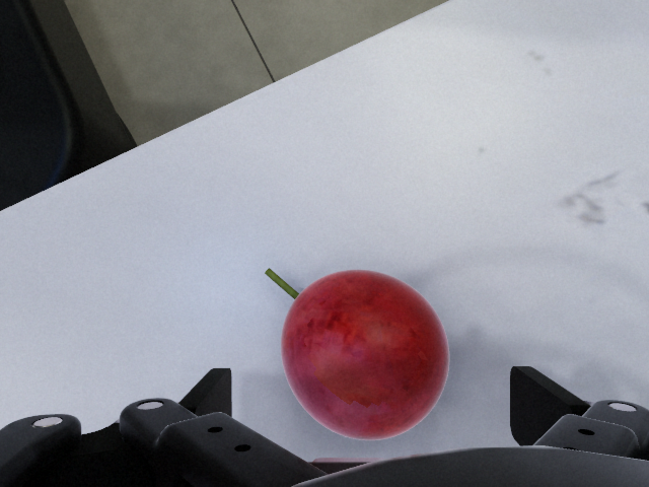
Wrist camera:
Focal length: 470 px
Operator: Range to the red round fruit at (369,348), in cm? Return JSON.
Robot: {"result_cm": 15}
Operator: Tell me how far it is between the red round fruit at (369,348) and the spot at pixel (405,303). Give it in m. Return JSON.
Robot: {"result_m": 0.02}
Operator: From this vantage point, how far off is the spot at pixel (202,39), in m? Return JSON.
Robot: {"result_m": 0.82}
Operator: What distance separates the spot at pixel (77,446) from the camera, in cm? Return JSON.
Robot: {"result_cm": 10}
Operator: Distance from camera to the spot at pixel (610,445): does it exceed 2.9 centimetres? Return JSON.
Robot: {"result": true}
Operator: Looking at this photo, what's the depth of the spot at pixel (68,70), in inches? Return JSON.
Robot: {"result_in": 23}
